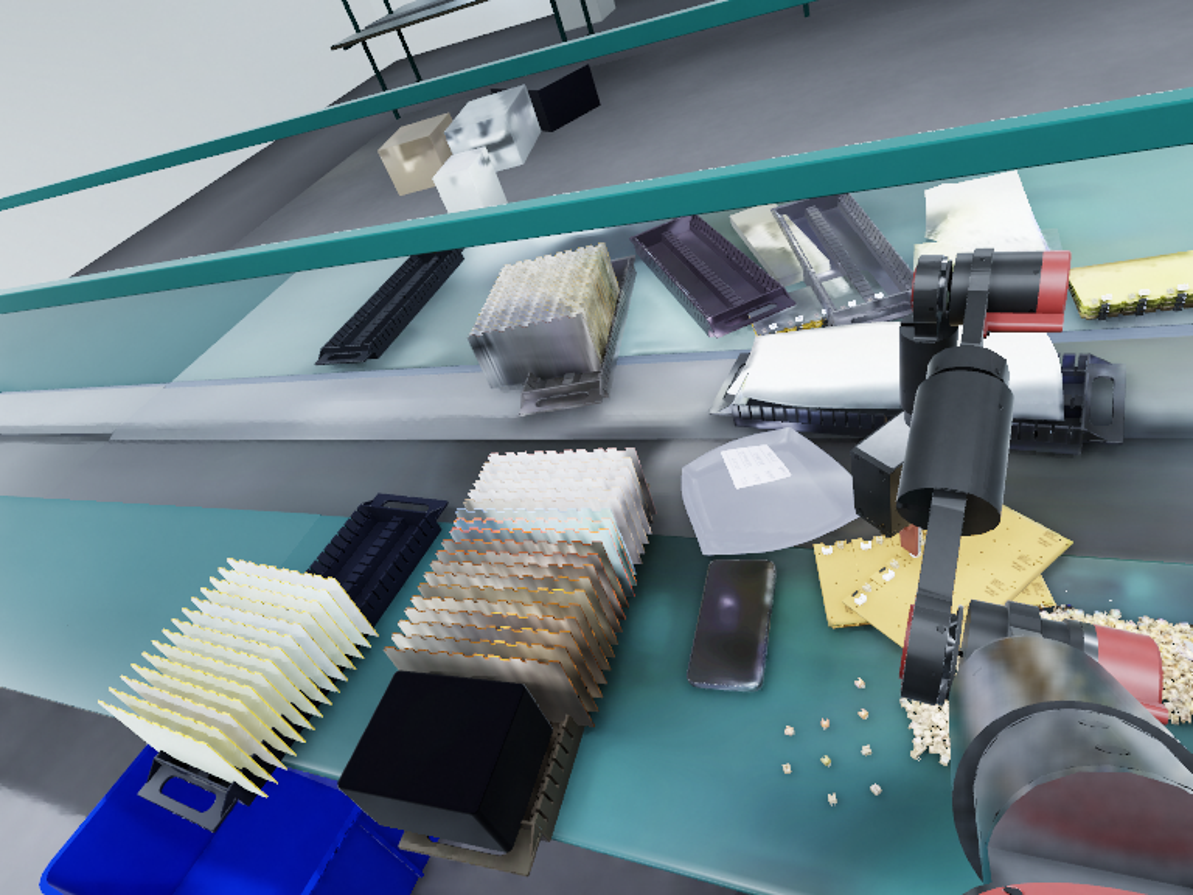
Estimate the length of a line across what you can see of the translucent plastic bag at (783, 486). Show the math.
Physical size: about 19.5 cm
Opposite edges: (688, 514), (844, 469)
Apparent size = sqrt((844 - 688)^2 + (514 - 469)^2) = 162 px
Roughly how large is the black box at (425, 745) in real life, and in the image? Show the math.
Physical size: about 16.7 cm
Opposite edges: (366, 725), (535, 783)
Apparent size = sqrt((535 - 366)^2 + (783 - 725)^2) = 179 px
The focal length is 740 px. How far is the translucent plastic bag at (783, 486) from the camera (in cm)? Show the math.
Distance from the camera = focal length * physical size / apparent size = 740 * 19.5 / 162 = 89.1 cm
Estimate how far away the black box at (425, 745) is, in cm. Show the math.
Distance from the camera = focal length * physical size / apparent size = 740 * 16.7 / 179 = 69.0 cm
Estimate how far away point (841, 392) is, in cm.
96.9
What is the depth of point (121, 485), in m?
1.479
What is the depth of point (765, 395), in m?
1.019
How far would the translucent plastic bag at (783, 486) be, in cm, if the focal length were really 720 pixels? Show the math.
Distance from the camera = focal length * physical size / apparent size = 720 * 19.5 / 162 = 86.7 cm
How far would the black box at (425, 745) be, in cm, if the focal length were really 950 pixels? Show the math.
Distance from the camera = focal length * physical size / apparent size = 950 * 16.7 / 179 = 88.6 cm
